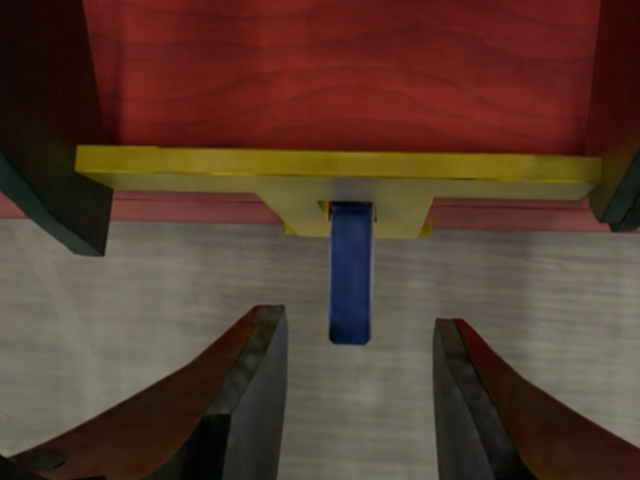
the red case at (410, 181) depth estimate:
0.118 m
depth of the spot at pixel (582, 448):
0.084 m
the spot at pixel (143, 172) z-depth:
0.118 m
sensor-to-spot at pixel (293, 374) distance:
0.219 m
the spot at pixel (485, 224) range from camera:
0.205 m
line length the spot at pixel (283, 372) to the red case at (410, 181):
0.045 m
